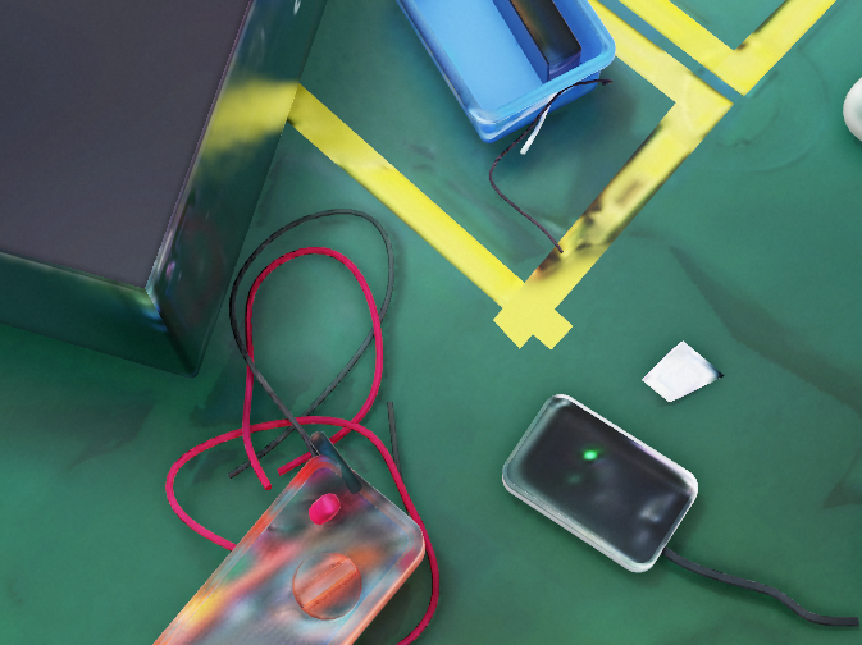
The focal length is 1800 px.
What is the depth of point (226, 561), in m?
1.015
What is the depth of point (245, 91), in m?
1.038
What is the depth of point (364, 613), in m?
0.998
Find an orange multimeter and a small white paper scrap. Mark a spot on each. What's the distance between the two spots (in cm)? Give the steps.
Orange multimeter: at (338, 554), depth ≈ 100.8 cm
Small white paper scrap: at (693, 367), depth ≈ 106.6 cm
Offset across the image ≈ 23.4 cm
Depth offset = 106.6 − 100.8 = 5.8 cm
Total distance = √(offset across the image² + depth offset²) = √(23.4² + 5.8²) = 24.1 cm
